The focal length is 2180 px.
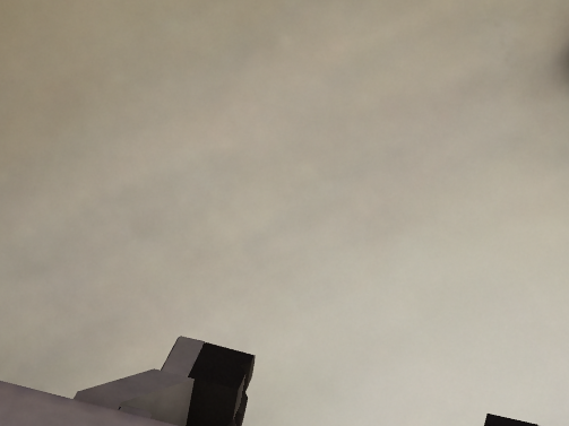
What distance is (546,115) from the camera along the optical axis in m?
0.54

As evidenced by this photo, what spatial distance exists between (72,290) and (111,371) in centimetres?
2.2

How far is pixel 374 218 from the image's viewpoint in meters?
0.53

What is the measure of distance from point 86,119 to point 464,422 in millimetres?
120

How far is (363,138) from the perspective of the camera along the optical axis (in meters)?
0.54

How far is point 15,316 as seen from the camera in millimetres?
531

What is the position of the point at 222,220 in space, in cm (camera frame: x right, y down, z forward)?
(-1.5, 0.2, 53.5)

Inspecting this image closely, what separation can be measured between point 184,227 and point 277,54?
0.164 feet

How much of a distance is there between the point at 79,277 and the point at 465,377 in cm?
9.7

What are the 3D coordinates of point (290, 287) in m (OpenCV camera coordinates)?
(0.001, 0.018, 0.530)

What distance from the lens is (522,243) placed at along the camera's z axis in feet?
1.74

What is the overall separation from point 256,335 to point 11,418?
184mm

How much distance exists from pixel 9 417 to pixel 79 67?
0.21m

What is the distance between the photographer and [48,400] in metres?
0.35

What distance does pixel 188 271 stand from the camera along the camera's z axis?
532 mm

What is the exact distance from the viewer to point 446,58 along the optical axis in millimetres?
544

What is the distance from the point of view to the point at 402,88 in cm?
54.2

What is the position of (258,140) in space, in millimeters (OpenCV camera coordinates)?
(-6, -18, 540)
